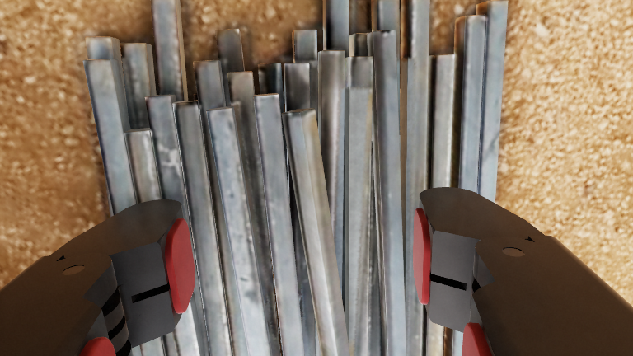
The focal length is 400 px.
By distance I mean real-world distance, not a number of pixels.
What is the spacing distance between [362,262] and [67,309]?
0.142m

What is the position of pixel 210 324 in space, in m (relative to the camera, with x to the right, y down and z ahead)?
(-0.056, 0.077, 0.209)

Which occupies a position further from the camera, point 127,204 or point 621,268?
point 621,268

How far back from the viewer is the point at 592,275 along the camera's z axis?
10.4 cm

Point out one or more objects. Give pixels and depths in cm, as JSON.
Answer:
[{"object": "grey metal rod", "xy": [311, 180], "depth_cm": 18.2}]

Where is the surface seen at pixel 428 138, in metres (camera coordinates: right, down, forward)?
(0.061, -0.021, 0.218)

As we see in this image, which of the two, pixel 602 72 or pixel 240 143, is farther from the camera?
pixel 602 72

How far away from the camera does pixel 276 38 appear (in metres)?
0.202

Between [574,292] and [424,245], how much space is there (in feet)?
0.173

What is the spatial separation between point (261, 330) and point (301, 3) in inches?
6.54

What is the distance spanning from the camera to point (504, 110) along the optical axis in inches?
9.01

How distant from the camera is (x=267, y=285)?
8.19 inches

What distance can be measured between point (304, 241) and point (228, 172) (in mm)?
50

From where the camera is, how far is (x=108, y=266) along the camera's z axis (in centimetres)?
12.2

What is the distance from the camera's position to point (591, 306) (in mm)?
92

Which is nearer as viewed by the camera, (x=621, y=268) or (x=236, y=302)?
(x=236, y=302)

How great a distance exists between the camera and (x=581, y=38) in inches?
8.85

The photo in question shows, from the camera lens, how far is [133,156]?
7.21 inches
